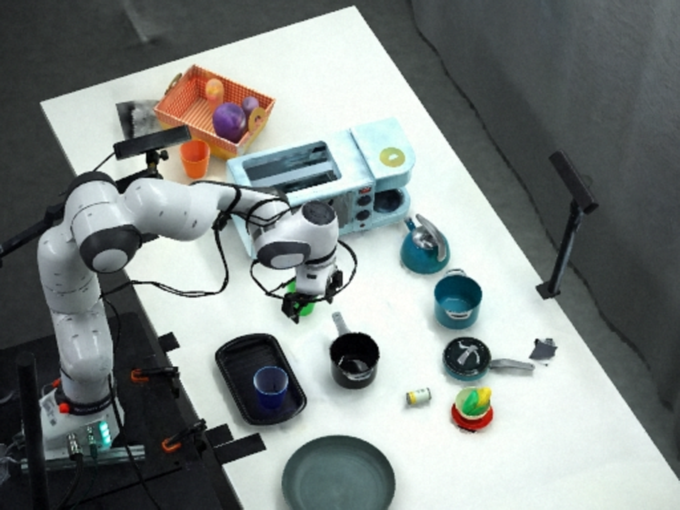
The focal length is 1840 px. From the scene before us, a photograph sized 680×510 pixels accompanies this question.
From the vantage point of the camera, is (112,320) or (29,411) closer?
(29,411)

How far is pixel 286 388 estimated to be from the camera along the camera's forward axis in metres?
4.15

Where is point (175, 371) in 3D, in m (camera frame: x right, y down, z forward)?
(-0.374, 0.265, 4.190)

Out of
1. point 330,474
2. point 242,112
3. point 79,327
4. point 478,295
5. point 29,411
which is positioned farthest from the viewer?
point 242,112

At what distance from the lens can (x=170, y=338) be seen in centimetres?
431.9

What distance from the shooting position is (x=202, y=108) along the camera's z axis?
15.708ft

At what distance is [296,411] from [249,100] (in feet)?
3.00

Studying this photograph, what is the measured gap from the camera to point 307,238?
147.50 inches

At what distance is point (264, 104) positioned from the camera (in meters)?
4.70

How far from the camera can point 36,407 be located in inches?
135.65

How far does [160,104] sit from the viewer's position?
4.67m

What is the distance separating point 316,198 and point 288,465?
0.66m

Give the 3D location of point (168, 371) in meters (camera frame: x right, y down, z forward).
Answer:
(-0.392, 0.265, 4.189)

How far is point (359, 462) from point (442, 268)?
0.59 metres

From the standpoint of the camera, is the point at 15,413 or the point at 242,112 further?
the point at 242,112

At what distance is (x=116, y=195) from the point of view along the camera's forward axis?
11.775ft

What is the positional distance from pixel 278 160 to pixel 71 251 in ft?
3.13
